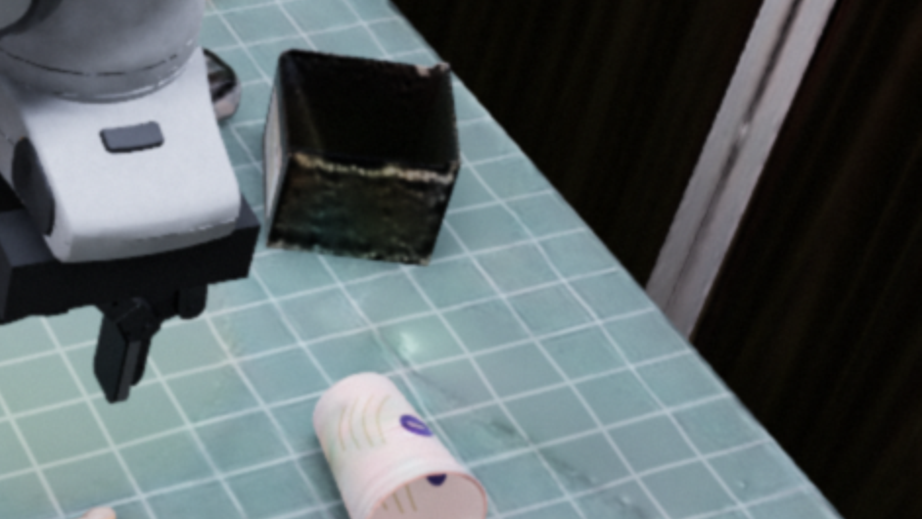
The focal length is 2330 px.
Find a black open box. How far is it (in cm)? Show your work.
Pixel: (390, 138)
Opposite edges: (351, 258), (370, 58)
Size in the image = √((370 − 351)² + (258 − 58)²) = 201 px
Physical size ≈ 13.2 cm
Depth = focal length × physical size / size in the image = 2330 × 13.2 / 201 = 153.0 cm
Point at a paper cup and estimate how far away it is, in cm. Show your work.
Pixel: (388, 516)
Opposite edges: (340, 489), (448, 450)
Size in the image = √((448 − 340)² + (489 − 450)²) = 115 px
Physical size ≈ 6.3 cm
Depth = focal length × physical size / size in the image = 2330 × 6.3 / 115 = 127.6 cm
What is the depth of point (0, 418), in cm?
131.9
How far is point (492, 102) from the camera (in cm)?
219.8
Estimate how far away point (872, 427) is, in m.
1.895
